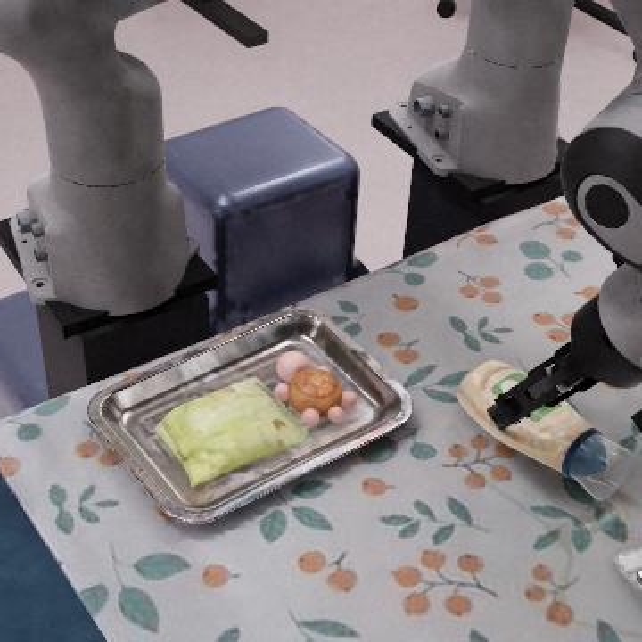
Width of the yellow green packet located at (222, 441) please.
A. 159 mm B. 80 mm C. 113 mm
C
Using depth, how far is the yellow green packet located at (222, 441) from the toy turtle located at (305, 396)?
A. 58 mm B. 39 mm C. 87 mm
C
